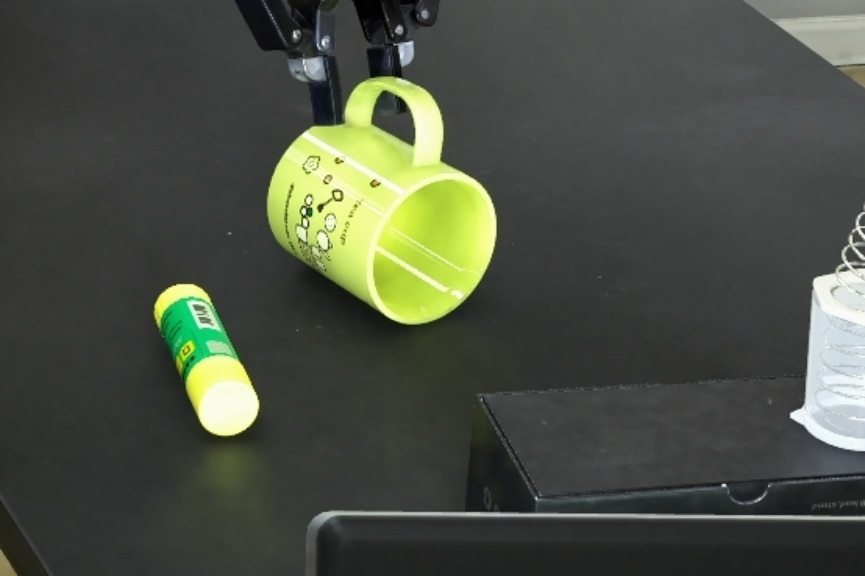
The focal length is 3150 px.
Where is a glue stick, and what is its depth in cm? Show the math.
Position in the image: (180, 303)
Edges: (165, 342), (218, 319)
Apparent size = √((218 - 165)² + (342 - 319)²) = 58 px
Actual size ≈ 2.9 cm
Depth = focal length × actual size / apparent size = 3150 × 2.9 / 58 = 157.5 cm
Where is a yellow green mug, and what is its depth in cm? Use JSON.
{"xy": [356, 236], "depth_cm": 164.7}
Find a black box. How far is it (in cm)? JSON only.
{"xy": [684, 419], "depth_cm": 145.5}
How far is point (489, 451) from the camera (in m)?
1.44
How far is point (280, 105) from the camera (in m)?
1.94
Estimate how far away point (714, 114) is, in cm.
198.9
